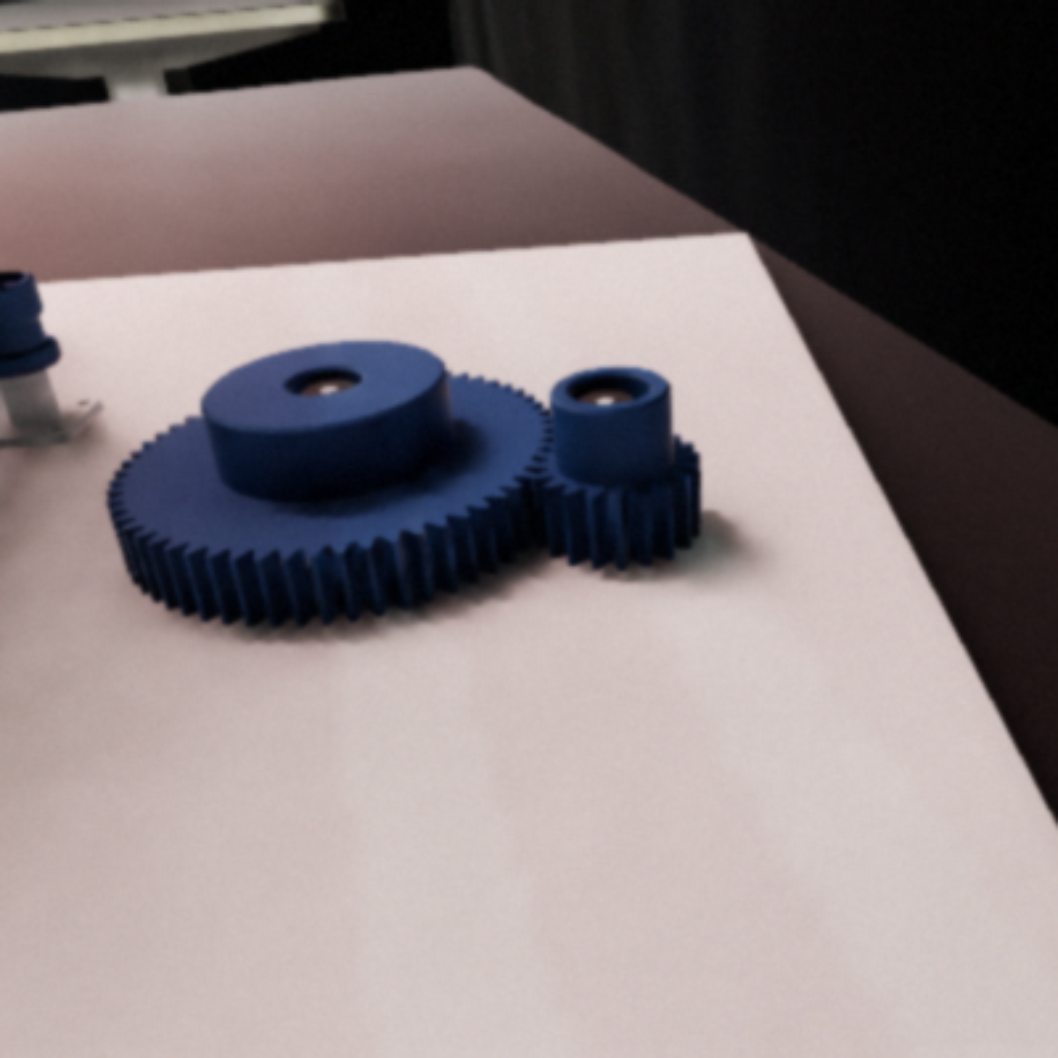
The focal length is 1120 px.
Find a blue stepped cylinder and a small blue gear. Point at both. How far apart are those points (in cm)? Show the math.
Blue stepped cylinder: at (17, 337), depth ~ 18.9 cm
Small blue gear: at (644, 482), depth ~ 14.2 cm
Offset in the image plane ~ 10.7 cm
Depth offset = 18.9 - 14.2 = 4.7 cm
Total distance = sqrt(offset in the image plane**2 + depth offset**2) = sqrt(10.7**2 + 4.7**2) = 11.7 cm
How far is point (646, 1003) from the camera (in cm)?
8.6
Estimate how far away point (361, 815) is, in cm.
10.7
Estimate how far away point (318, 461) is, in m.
0.14
